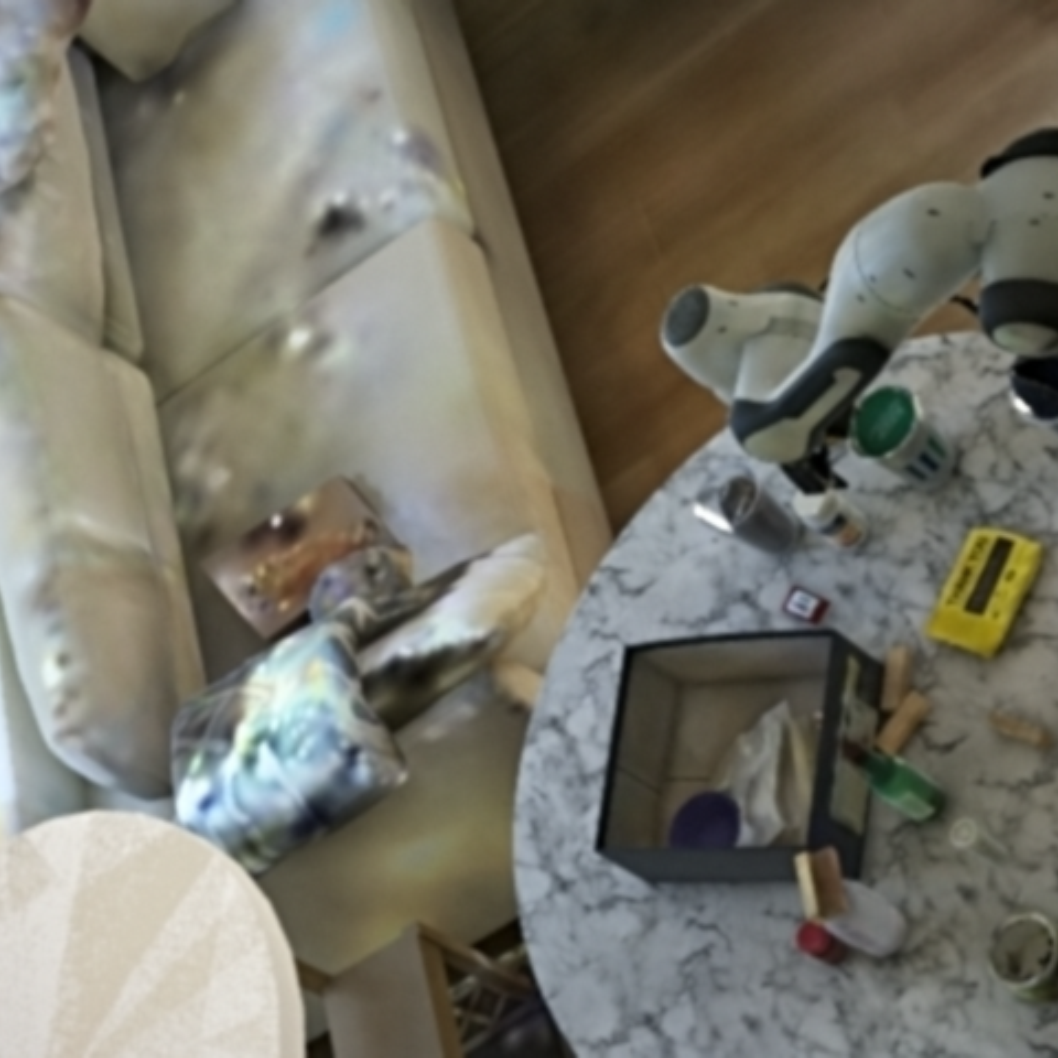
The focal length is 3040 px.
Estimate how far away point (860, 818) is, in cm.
343.5
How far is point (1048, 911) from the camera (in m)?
3.262
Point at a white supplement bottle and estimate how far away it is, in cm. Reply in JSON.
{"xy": [845, 521], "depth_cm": 358.8}
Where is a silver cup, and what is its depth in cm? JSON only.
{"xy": [924, 446], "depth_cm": 352.4}
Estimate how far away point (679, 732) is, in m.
3.658
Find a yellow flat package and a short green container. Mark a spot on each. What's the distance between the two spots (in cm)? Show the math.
Yellow flat package: at (986, 609), depth ≈ 345.2 cm
Short green container: at (1028, 940), depth ≈ 325.7 cm
Offset across the image ≈ 34.9 cm
Depth offset = 345.2 − 325.7 = 19.5 cm
Total distance = √(offset across the image² + depth offset²) = √(34.9² + 19.5²) = 40.0 cm
